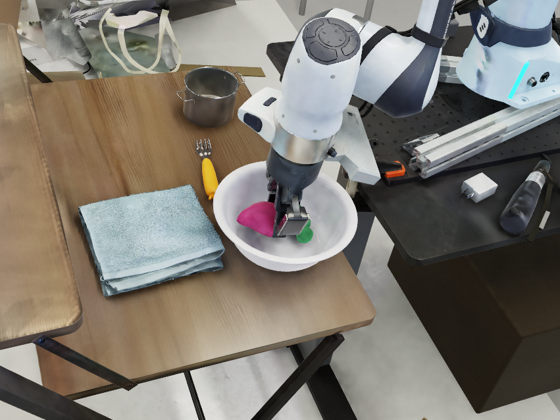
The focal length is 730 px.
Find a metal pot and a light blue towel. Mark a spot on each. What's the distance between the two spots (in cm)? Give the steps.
Metal pot: at (201, 89), depth ≈ 133.7 cm
Light blue towel: at (119, 237), depth ≈ 103.0 cm
Offset across the image ≈ 24.6 cm
Depth offset = 133.7 - 103.0 = 30.7 cm
Total distance = √(offset across the image² + depth offset²) = √(24.6² + 30.7²) = 39.3 cm
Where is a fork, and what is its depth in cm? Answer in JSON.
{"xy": [210, 173], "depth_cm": 116.8}
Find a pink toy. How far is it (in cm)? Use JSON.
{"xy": [264, 218], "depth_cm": 106.7}
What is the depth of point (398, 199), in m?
1.17
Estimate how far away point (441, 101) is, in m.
1.39
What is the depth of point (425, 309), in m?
1.89
